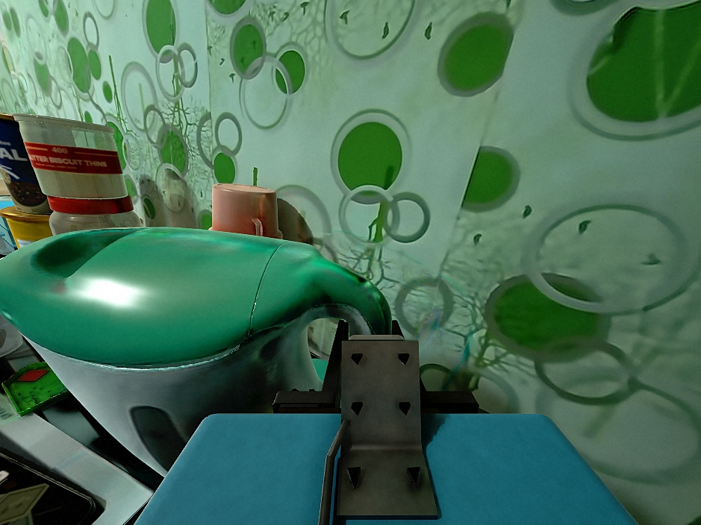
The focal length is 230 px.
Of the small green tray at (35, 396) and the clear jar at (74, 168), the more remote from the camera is the clear jar.
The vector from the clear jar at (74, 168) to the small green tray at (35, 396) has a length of 13.0 in.
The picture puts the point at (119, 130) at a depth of 22.7 in.
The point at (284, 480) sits 2.8 in from the camera.
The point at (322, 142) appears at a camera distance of 12.8 in.
